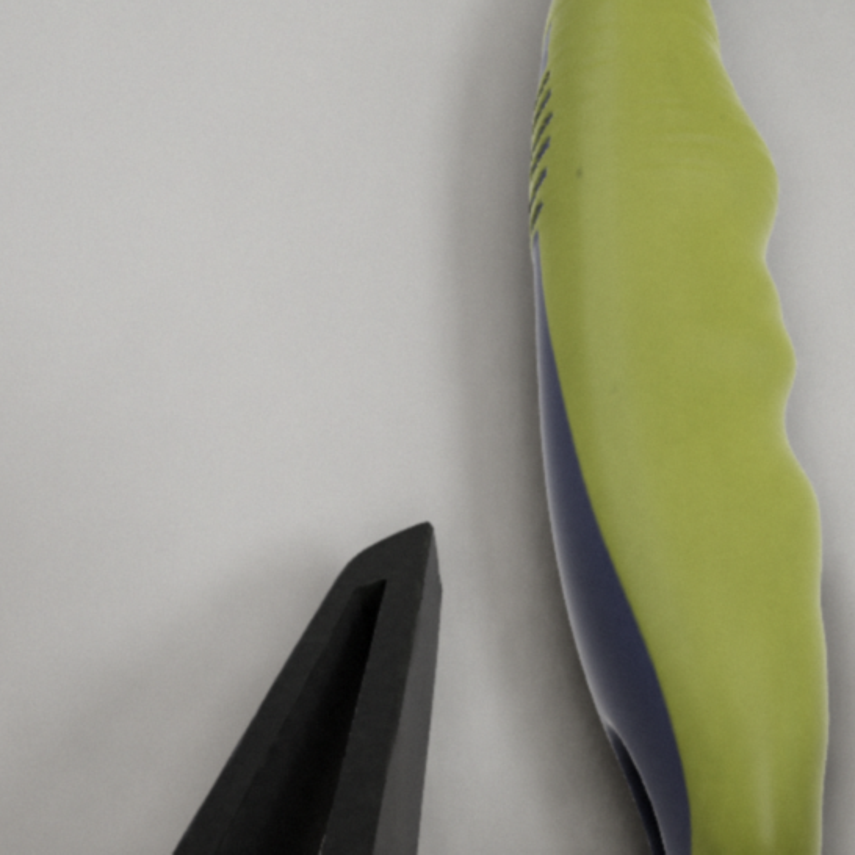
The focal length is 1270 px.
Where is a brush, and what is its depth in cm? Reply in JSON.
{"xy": [728, 547], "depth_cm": 12.1}
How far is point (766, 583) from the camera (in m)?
0.12
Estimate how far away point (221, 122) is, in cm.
17.9
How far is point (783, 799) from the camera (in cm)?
11.2
